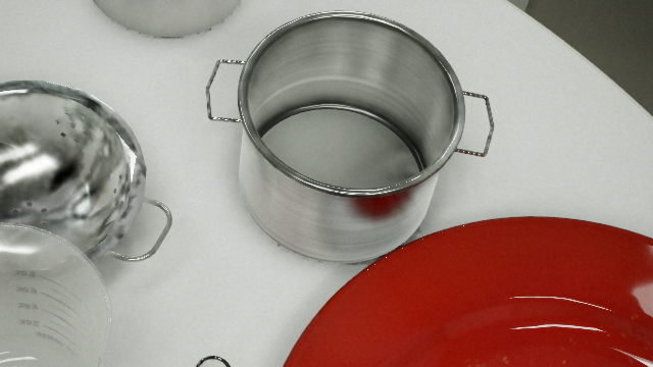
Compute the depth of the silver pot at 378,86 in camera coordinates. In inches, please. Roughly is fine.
Roughly 27 inches

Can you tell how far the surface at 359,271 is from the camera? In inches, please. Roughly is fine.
Roughly 26 inches

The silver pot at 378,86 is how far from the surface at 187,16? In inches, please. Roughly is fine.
Roughly 4 inches

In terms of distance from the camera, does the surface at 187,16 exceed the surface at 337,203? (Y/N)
Y

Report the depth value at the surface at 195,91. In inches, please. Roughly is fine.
Roughly 27 inches

